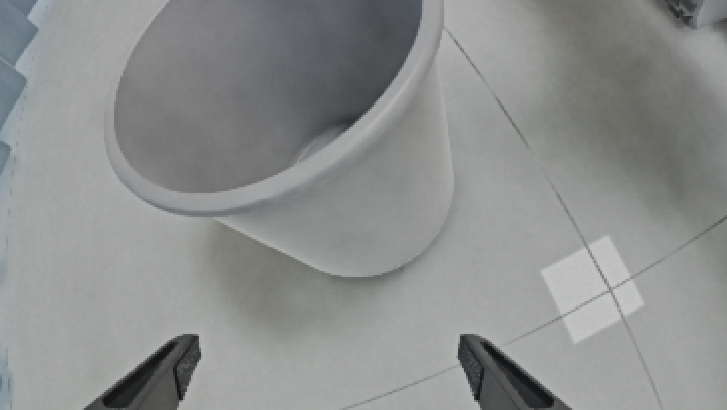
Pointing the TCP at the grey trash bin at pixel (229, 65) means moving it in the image up.
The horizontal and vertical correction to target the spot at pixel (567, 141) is 233 millimeters right and 57 millimeters up.
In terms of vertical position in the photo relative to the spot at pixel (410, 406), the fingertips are further up.
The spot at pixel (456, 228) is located 284 millimeters from the end effector's fingertips.
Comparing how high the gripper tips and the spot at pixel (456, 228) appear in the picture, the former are lower.
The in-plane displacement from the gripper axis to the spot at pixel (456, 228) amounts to 118 millimeters right and 28 millimeters down.
